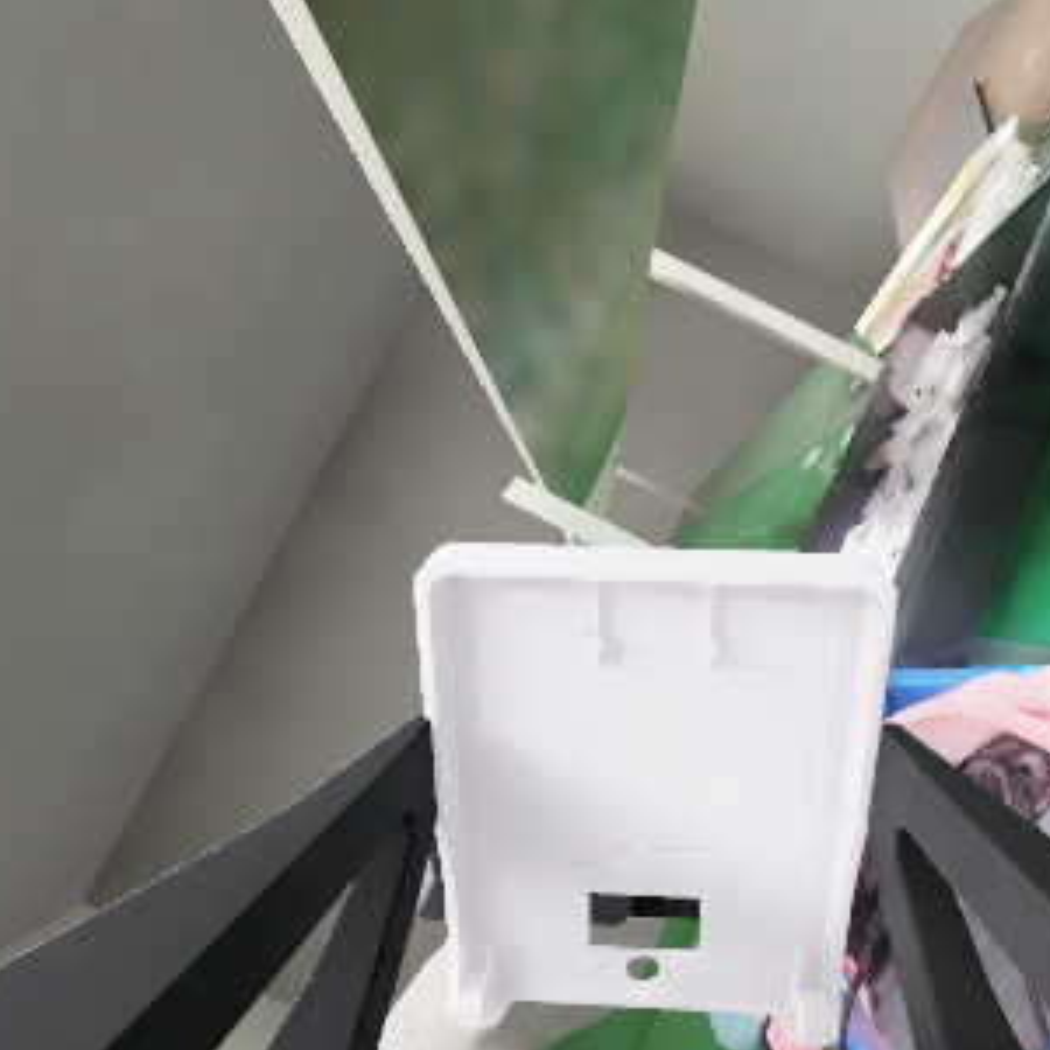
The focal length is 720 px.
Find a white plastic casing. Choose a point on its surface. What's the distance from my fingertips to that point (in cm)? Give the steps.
Where the fingertips would meet: pixel (651, 752), depth ≈ 11.2 cm
White plastic casing: pixel (610, 747), depth ≈ 11.8 cm
Ahead = object depth - fingertip depth = 11.8 - 11.2 = 0.6 cm
Right of the fingertips ≈ -0.6 cm
Down from the fingertips ≈ 0.1 cm
Distance = sqrt(ahead^2 + right^2 + down^2) = sqrt(0.6^2 + (-0.6)^2 + 0.1^2) = 0.9 cm
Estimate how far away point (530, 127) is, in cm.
39.6
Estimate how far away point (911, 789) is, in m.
0.092
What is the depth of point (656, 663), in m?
0.112
